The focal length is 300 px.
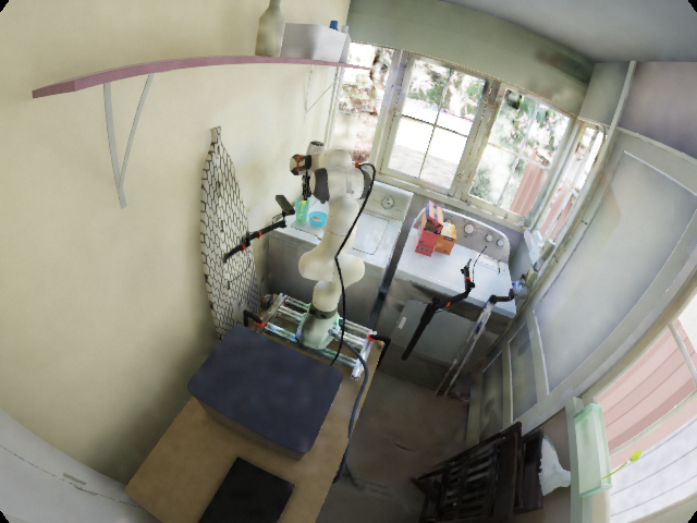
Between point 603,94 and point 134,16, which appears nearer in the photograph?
point 134,16

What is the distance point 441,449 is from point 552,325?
1.074 metres

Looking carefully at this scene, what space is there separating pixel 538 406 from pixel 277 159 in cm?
186.0

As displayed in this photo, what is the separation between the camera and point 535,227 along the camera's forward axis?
1834 mm

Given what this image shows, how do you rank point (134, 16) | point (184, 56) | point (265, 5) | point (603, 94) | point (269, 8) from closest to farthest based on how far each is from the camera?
point (134, 16) < point (184, 56) < point (269, 8) < point (265, 5) < point (603, 94)

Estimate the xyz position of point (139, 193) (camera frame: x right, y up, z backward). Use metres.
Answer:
(-0.647, 0.211, -0.741)

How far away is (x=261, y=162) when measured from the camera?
54.84 inches

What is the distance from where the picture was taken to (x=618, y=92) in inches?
35.29

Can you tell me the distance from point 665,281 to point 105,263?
1.784 metres

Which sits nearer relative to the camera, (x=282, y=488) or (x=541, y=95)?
(x=282, y=488)

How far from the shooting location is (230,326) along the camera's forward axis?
1424 mm

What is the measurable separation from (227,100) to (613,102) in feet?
6.191

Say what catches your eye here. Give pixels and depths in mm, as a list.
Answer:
- storage tub (261, 401): 814 mm
- orange detergent box (431, 218): 1547 mm

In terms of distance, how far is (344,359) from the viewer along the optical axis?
122.4 cm

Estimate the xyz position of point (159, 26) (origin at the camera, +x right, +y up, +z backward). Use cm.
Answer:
(-52.7, 65.4, -51.5)

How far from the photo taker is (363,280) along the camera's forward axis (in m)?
1.608

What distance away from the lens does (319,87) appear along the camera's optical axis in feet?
5.385

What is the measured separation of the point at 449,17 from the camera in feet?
4.368
